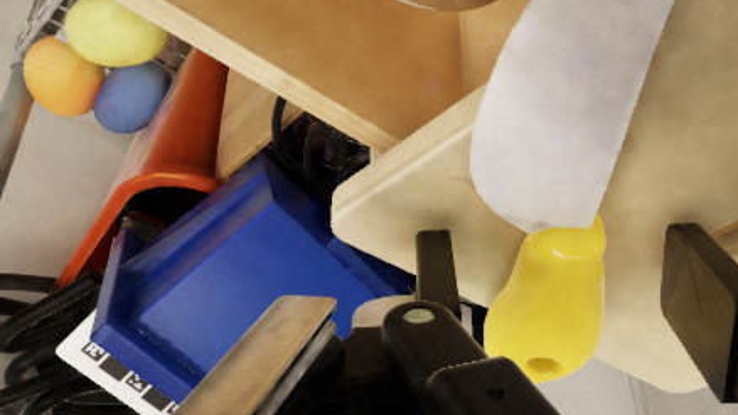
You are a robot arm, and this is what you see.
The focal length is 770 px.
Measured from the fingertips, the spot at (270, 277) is 31.9 cm away.
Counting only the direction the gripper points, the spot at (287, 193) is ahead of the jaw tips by 31.8 cm.
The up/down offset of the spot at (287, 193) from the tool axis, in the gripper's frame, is 9.6 cm down.
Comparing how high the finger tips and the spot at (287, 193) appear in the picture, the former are lower.
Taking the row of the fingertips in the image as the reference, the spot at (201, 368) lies below it.
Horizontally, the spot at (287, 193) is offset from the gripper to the left.
